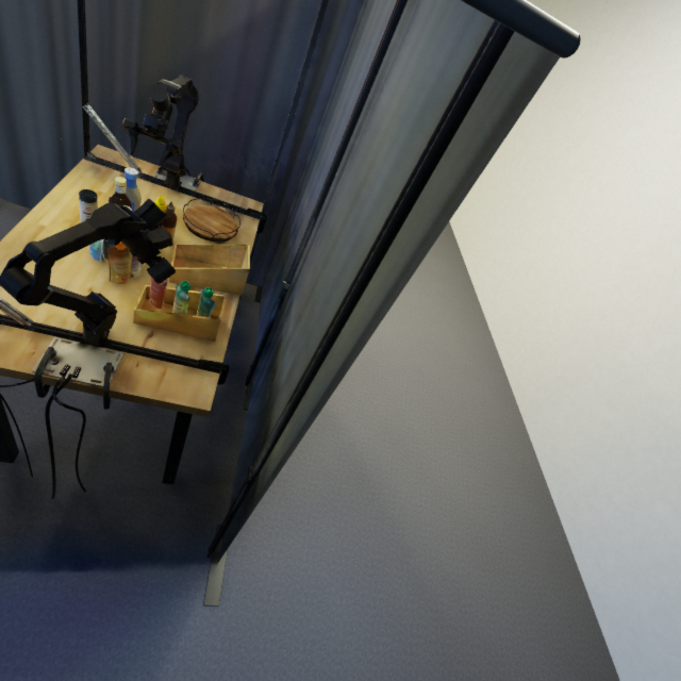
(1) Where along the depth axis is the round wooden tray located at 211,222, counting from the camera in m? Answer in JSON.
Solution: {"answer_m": 1.75}
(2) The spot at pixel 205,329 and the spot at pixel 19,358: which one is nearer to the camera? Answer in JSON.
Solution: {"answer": "spot at pixel 19,358"}
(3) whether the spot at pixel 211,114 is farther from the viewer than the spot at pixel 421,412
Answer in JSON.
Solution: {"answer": false}
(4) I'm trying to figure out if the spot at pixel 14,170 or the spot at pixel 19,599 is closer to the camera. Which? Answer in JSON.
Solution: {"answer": "spot at pixel 19,599"}
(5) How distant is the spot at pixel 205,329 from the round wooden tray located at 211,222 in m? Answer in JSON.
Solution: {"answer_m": 0.63}
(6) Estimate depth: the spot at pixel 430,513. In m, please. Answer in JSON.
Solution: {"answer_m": 2.22}
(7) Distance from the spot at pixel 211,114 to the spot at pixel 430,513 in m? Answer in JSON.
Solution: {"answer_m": 2.37}
